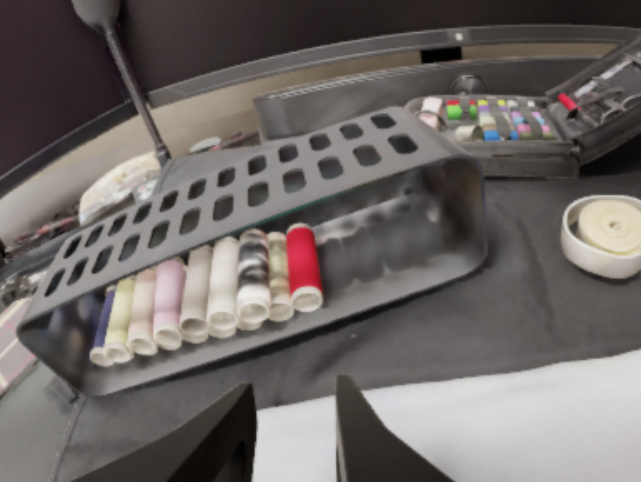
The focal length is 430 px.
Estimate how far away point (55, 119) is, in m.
0.34
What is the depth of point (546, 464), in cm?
13.3
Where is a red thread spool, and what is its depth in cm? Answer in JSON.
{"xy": [300, 271], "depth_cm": 23.5}
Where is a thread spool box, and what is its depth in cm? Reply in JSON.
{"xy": [362, 204], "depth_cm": 27.8}
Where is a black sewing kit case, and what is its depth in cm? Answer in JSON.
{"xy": [533, 155], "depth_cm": 26.2}
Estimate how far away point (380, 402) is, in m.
0.18
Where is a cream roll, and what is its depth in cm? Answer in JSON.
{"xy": [621, 219], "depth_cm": 20.5}
